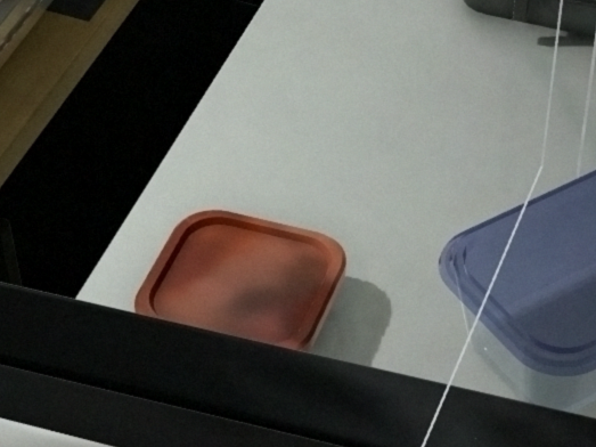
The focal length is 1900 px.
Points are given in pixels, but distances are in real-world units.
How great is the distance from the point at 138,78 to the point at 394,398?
171.4 cm

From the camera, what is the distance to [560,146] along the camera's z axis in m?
1.184

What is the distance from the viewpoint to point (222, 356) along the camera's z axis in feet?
2.018

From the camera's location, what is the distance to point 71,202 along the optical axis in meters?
2.137

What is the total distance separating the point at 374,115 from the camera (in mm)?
1206

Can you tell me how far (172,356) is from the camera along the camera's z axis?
0.615m

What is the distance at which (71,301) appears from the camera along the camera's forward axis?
633 mm

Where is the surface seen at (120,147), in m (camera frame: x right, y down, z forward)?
(-0.206, -0.088, 2.200)

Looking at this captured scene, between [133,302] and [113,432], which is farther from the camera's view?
[133,302]

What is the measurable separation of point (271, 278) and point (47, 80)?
1.722ft

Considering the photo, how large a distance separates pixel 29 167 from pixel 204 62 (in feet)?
0.874

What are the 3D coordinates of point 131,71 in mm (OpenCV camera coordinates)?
(-201, -183, 2294)

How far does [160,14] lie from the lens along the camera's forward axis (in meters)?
2.370

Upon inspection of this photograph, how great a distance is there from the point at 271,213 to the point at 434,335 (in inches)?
5.37

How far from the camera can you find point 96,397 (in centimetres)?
60.3

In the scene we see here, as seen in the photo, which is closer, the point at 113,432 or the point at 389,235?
the point at 113,432

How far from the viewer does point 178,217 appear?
1139 millimetres

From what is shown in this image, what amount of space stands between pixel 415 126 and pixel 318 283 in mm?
184

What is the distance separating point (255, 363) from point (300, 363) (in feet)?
0.047

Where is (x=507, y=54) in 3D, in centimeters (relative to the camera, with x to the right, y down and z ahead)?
(13.8, -11.1, 125.0)
